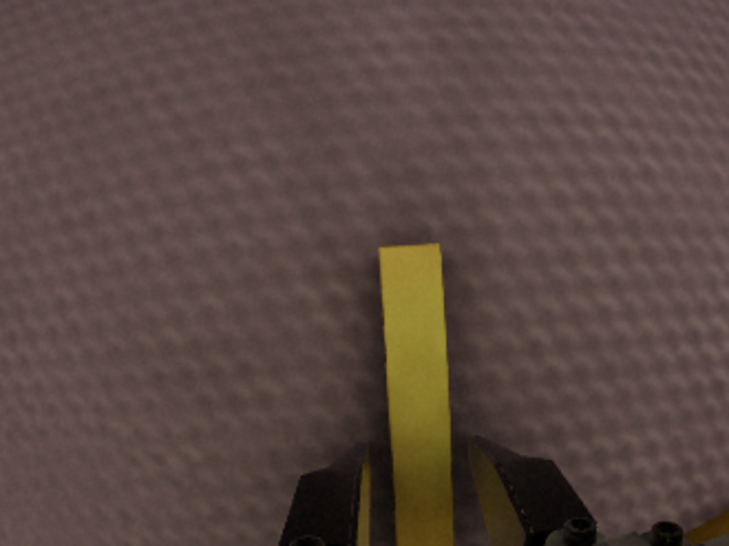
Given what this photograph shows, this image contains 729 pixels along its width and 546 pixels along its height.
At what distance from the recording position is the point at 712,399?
0.450 ft

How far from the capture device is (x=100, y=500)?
14.1 cm

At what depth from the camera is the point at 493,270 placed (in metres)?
0.14

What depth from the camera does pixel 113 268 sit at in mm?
148

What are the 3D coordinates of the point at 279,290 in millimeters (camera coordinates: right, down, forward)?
(-24, 5, 145)

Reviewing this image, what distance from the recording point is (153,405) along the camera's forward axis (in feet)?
0.47

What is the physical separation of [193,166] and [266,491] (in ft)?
0.32

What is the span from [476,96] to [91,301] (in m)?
0.13

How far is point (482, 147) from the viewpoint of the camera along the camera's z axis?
14.7 centimetres

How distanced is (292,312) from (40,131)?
0.11 meters

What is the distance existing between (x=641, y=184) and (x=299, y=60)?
109 mm

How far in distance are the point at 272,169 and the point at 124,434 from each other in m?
0.09

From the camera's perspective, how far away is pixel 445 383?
0.12 metres

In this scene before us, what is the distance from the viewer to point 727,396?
137 millimetres

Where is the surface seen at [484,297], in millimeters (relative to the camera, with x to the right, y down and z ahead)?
(33, 6, 143)

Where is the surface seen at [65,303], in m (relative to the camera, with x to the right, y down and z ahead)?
(-0.094, 0.006, 0.148)

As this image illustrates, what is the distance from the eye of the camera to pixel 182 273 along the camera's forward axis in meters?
0.15
